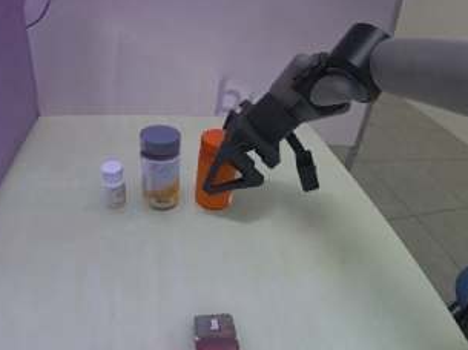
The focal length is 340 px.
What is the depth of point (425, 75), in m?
0.213
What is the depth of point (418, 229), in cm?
172.4
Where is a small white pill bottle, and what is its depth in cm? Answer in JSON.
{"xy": [115, 203], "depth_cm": 44.9}
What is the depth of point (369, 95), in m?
0.296
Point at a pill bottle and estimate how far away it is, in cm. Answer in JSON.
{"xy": [152, 171], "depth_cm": 42.7}
